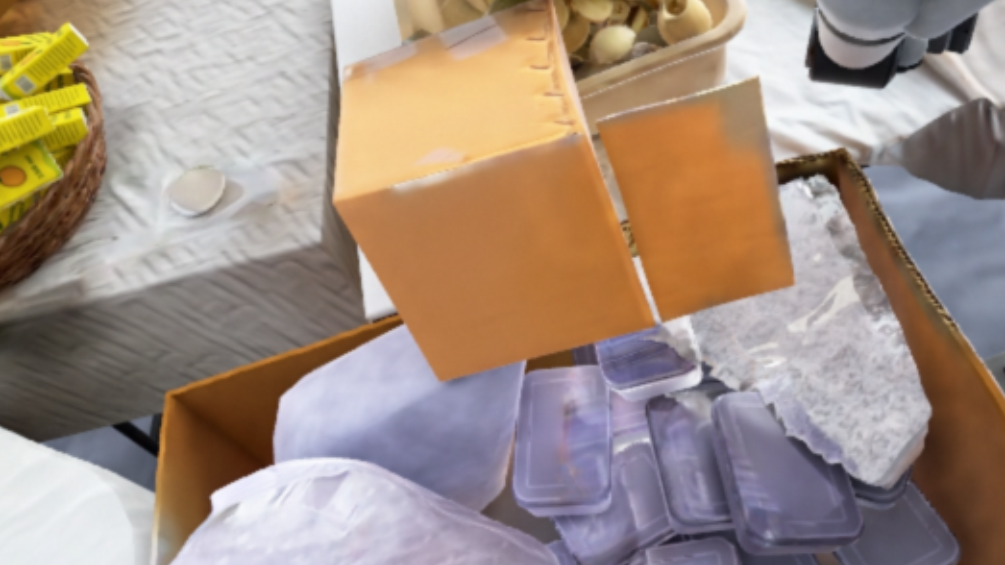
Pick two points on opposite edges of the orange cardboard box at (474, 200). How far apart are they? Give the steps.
Actual span ≈ 18.1 cm
Endpoints: (353, 239), (597, 161)
Span in pixels = sqrt((597 - 353)^2 + (239 - 161)^2) = 256 px
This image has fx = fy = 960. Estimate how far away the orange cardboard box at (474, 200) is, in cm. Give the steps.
Depth = focal length * actual span / span in pixels = 960 * 18.1 / 256 = 67.9 cm
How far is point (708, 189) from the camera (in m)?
0.639
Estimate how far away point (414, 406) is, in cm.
81.0
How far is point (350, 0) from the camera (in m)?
1.247
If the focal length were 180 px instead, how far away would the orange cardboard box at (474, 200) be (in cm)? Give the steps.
Depth = focal length * actual span / span in pixels = 180 * 18.1 / 256 = 12.7 cm
